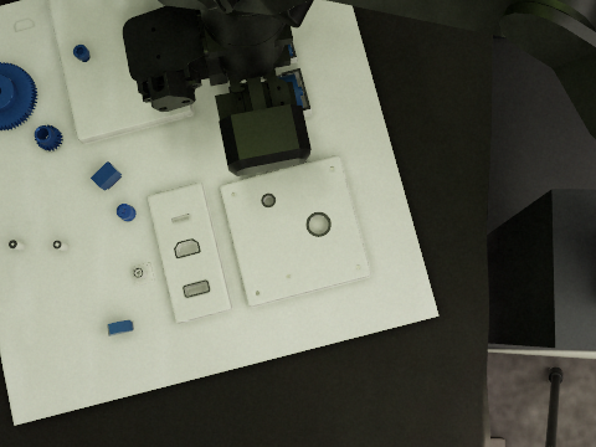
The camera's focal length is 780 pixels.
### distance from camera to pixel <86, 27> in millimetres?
719 millimetres

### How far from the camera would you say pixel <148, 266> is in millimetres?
698 millimetres

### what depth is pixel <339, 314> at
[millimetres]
682 millimetres

